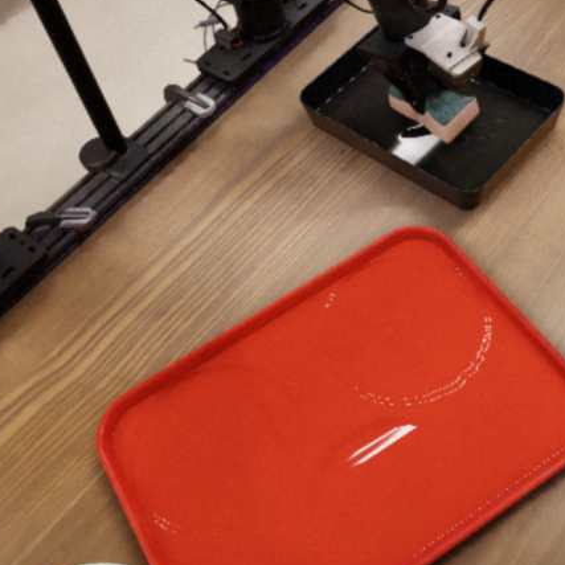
Operator: How far into the scene is the red tray near (x=359, y=428), counting from the camera? Use m.
Robot: 0.81m
Operator: Work out how far the surface at (x=183, y=224) is from the camera's viewpoint. Use m.
Robot: 1.01m
Operator: The surface at (x=454, y=181) vs the surface at (x=307, y=24): is the first one farther from the camera? Return a boolean.
Robot: false
